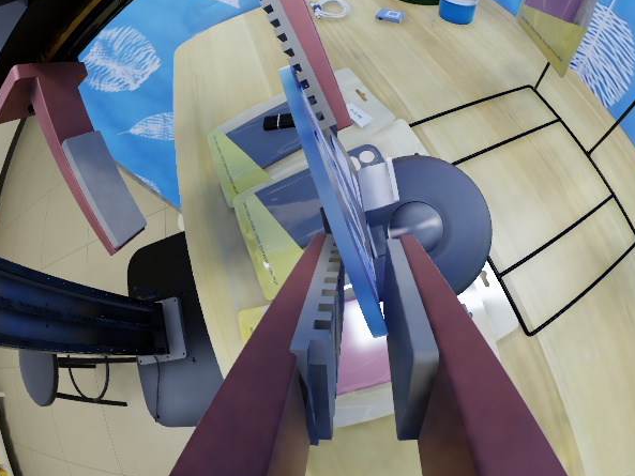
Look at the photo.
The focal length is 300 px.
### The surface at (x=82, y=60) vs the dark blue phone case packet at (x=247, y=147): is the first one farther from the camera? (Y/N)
Y.

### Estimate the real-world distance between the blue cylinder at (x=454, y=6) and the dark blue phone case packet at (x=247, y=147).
37.8 centimeters

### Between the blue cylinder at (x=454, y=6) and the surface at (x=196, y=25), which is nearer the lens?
The closer one is the blue cylinder at (x=454, y=6).

